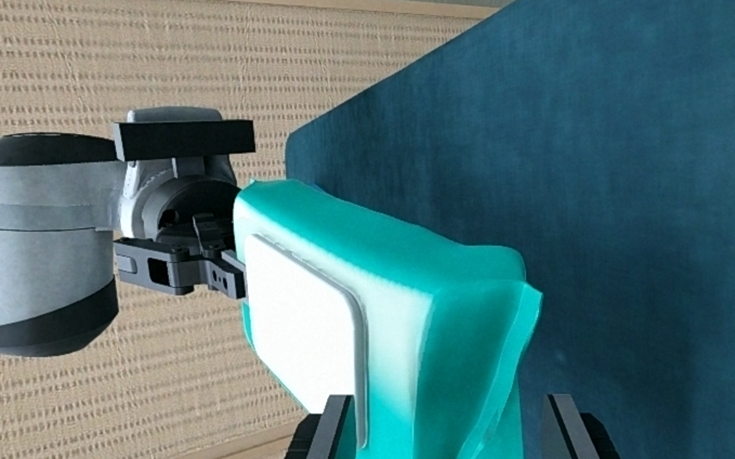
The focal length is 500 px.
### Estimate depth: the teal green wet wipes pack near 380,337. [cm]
16.3 cm

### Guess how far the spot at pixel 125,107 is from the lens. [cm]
109.9 cm

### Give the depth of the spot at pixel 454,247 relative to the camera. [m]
0.167 m

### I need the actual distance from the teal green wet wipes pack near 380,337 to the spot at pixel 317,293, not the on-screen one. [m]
0.034 m

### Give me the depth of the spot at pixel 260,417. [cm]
121.0 cm

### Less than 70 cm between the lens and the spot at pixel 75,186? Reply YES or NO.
YES

